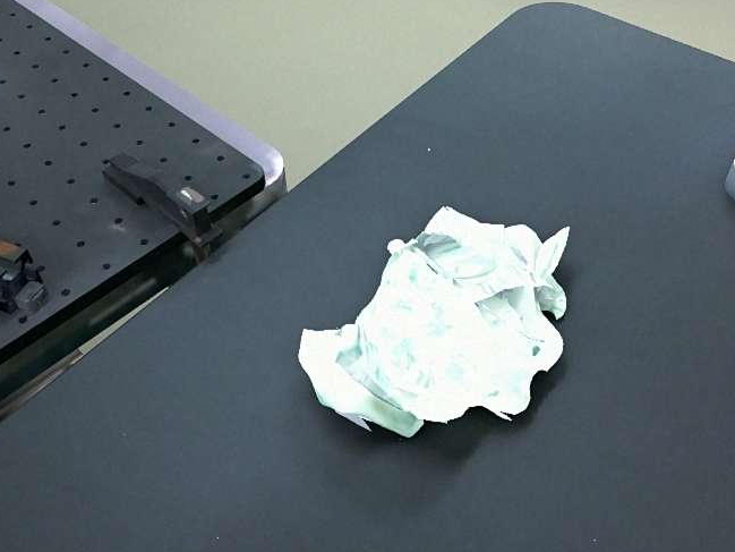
Say the depth of pixel <666, 203>.
565 mm
Can you tell if the crumpled white cloth near <495, 286> is more than 200 mm away from the camera?
Yes
I'm trying to figure out if pixel <432, 190> or pixel <451, 325> is closer to the camera. Which?
Pixel <451, 325>
I need the actual distance from the crumpled white cloth near <495, 286> to pixel <447, 484>, not the on-screen one.
124 mm
